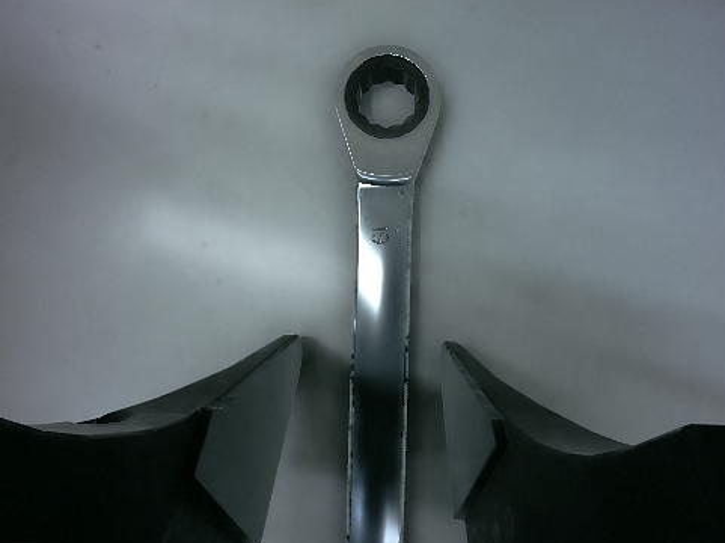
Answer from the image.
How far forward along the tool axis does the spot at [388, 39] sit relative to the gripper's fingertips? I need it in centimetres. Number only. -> 8.8
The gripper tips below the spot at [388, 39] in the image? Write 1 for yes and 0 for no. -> 1
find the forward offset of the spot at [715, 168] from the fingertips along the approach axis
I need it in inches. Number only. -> 2.1
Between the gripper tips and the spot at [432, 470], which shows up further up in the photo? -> the gripper tips
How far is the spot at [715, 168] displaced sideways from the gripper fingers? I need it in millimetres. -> 118 to the right
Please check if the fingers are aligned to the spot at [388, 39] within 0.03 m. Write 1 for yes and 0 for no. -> 0
